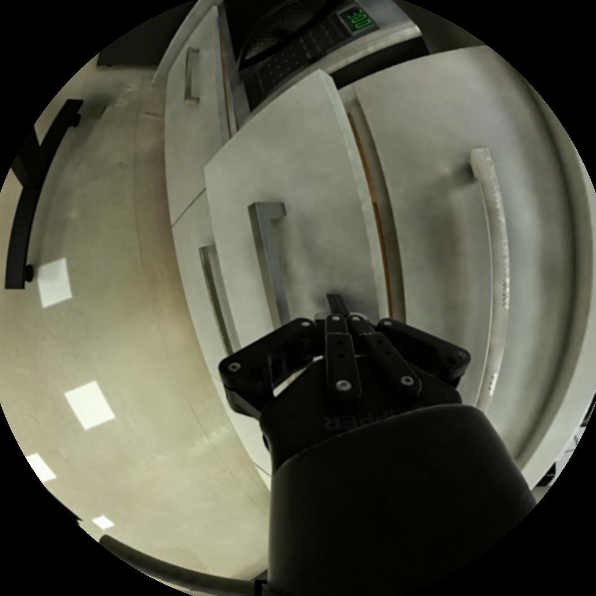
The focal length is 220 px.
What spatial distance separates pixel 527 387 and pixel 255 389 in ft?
0.716

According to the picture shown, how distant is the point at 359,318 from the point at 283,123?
6.97 inches

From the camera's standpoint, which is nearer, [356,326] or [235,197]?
[356,326]

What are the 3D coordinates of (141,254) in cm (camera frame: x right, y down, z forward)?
(-48.0, -13.5, 54.0)

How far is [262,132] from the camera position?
169 millimetres

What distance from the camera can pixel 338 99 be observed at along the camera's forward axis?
0.123m

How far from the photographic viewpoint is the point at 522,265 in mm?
95

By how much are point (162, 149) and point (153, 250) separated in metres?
0.378

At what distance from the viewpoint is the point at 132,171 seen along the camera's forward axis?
481mm

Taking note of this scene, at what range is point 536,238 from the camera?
0.082 metres

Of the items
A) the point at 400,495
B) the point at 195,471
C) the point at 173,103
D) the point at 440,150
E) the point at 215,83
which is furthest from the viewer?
the point at 195,471

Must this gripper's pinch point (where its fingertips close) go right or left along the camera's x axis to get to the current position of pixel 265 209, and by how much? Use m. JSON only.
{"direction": "left", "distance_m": 0.053}

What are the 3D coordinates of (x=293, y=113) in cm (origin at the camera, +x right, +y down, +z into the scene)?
(-0.4, -16.0, 14.1)

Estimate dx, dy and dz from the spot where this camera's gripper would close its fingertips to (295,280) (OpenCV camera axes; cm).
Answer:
(-2.9, -2.2, 2.6)

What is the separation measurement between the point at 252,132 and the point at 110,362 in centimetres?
68.9

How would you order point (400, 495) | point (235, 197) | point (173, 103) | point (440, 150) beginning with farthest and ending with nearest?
point (173, 103) > point (235, 197) > point (440, 150) > point (400, 495)

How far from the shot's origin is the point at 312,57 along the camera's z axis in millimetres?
145

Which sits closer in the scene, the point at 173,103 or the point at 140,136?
the point at 173,103

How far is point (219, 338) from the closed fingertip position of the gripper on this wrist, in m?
0.367

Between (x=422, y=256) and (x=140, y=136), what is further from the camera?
(x=140, y=136)

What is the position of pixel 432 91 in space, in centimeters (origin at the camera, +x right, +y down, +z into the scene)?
(10.6, -16.3, 9.1)

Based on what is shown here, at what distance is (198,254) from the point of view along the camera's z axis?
0.428 meters

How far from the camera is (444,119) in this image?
0.098 meters

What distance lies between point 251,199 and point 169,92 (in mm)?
719

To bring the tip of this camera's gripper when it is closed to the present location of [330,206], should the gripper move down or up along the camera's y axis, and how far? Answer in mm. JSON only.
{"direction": "up", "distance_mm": 73}

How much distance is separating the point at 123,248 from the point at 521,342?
822mm

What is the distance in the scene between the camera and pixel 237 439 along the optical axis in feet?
2.524
